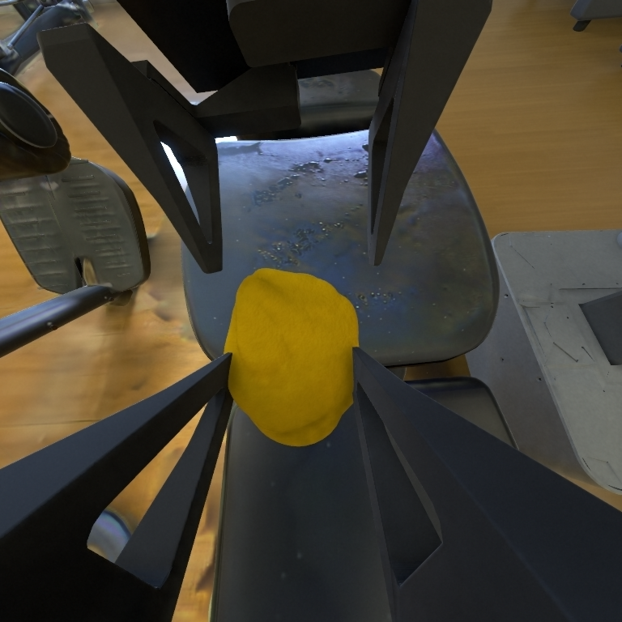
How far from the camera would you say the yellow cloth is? 8.0 cm.
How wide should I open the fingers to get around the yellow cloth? 5.6 cm.
